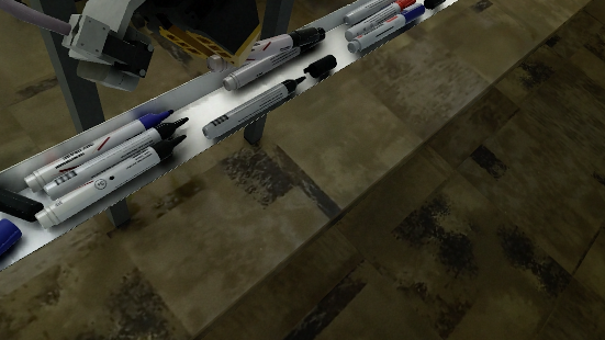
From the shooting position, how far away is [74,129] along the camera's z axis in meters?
1.298

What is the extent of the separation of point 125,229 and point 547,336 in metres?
1.244

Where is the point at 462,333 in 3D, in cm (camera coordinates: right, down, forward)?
(45.3, 46.3, 122.3)

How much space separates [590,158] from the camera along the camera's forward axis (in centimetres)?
170.5

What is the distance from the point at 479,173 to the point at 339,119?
537mm

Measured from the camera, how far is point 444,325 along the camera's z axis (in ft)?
4.017

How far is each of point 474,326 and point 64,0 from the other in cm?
124.3

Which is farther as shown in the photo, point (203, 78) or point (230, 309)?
point (230, 309)

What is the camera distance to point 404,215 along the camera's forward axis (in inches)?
54.48

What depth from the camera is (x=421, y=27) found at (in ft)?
6.251

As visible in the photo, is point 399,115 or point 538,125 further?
point 538,125

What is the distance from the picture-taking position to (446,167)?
4.997 ft

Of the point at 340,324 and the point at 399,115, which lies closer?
the point at 340,324

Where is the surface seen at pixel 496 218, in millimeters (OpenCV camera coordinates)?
(658, 165, 1454)

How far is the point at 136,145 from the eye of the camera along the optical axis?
14.60 inches

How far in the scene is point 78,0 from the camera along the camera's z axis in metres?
1.555

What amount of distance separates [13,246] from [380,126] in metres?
1.344
